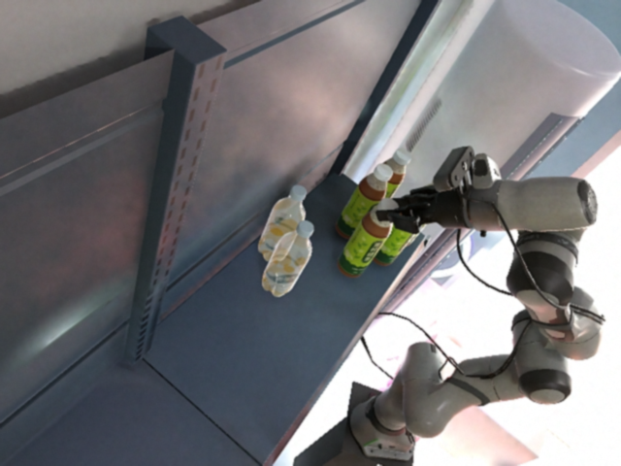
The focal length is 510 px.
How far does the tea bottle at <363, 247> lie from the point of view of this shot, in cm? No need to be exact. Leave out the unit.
103

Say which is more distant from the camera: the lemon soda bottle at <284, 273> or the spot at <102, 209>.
lemon soda bottle at <284, 273>

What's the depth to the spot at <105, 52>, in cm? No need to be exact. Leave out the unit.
43

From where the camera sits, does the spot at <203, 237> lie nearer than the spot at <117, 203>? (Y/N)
N.

